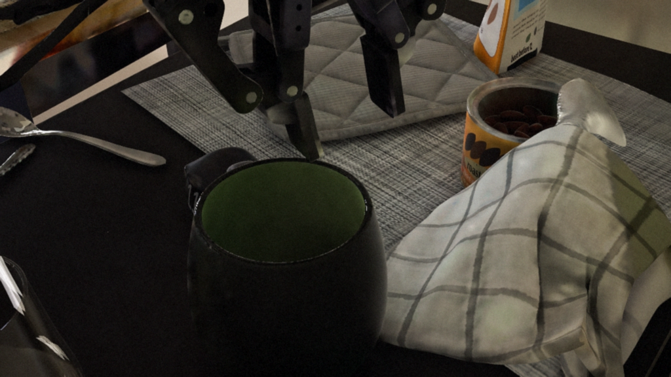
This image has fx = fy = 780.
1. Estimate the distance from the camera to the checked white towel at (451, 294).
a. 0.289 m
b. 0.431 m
b
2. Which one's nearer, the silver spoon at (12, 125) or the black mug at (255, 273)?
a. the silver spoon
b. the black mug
b
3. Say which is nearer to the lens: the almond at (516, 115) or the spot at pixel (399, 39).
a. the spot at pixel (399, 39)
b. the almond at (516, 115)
a
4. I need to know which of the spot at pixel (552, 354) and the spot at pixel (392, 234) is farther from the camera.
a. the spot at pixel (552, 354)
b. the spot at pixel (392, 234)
b
